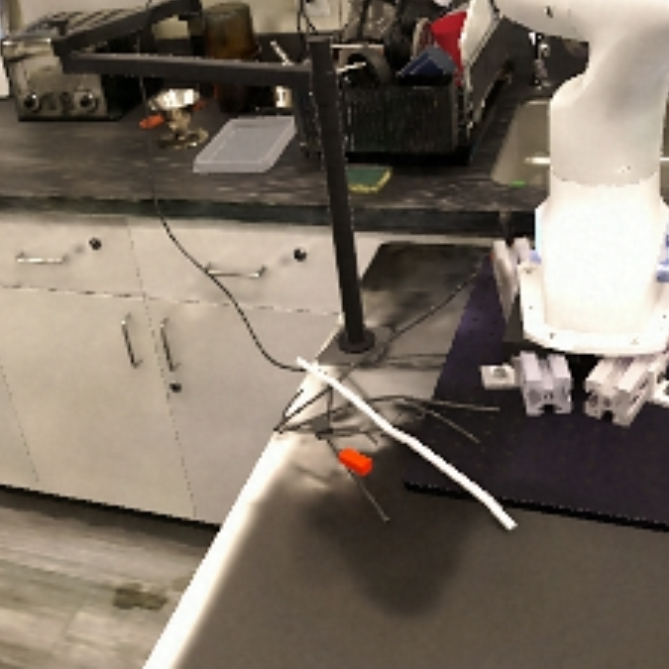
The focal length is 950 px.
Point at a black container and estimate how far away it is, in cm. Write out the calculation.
Pixel: (370, 120)
Edges: (398, 74), (398, 150)
Size in pixels = 150 - 74 = 76 px
True size: about 12.4 cm
Distance = focal length * true size / size in pixels = 950 * 12.4 / 76 = 155.0 cm
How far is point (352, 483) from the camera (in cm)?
94.6
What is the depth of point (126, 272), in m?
1.74
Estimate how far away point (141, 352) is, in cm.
182.3
